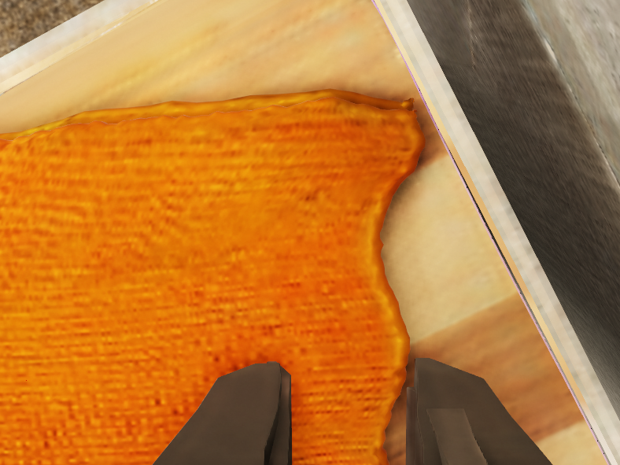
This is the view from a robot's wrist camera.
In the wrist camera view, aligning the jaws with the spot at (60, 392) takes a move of 52 millimeters left and 4 millimeters up.
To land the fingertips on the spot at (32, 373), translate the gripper 56 millimeters left, 8 millimeters up and 7 millimeters forward.
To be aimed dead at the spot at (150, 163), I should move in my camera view up.
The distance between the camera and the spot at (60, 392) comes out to 138 millimeters.
